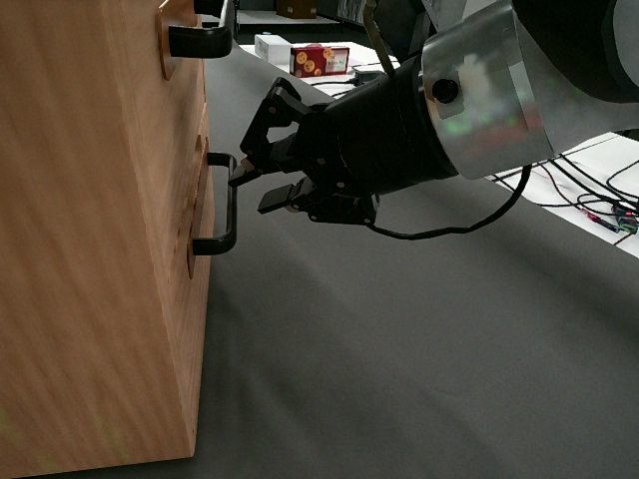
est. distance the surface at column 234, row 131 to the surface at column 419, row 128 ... 67.3 centimetres
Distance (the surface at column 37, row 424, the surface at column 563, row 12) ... 32.2 centimetres
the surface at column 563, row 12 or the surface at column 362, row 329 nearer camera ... the surface at column 563, row 12
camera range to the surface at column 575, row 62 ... 13.0 centimetres
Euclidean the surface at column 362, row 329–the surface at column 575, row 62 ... 33.4 centimetres
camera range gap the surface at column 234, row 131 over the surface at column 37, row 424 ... 58.5 centimetres
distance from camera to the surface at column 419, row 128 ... 21.2 centimetres
